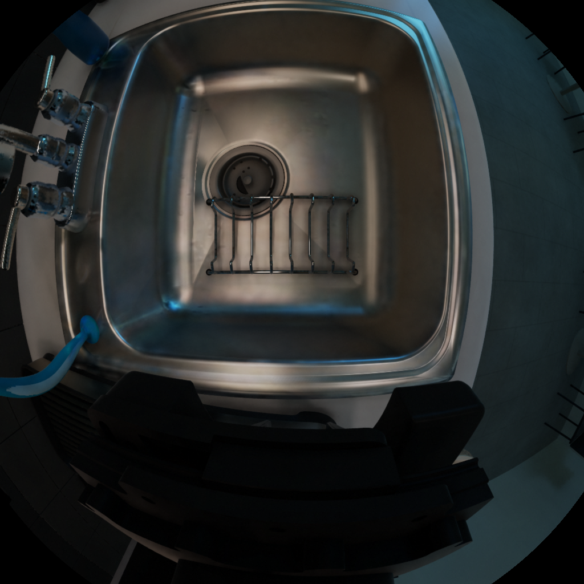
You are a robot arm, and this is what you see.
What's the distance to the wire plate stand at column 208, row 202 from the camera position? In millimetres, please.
312
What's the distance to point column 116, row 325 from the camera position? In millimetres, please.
212
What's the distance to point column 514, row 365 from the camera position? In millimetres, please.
1165
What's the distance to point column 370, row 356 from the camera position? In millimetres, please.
219
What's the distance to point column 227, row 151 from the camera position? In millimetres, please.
310
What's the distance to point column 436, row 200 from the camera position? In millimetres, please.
206
